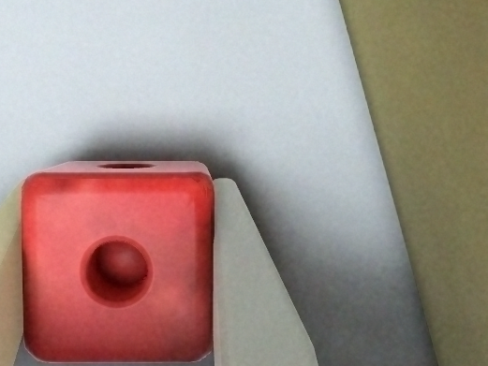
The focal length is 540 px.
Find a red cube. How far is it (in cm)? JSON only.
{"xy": [90, 222], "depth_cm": 9.5}
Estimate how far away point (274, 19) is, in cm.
13.0
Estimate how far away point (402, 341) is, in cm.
14.1
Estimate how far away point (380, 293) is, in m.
0.139
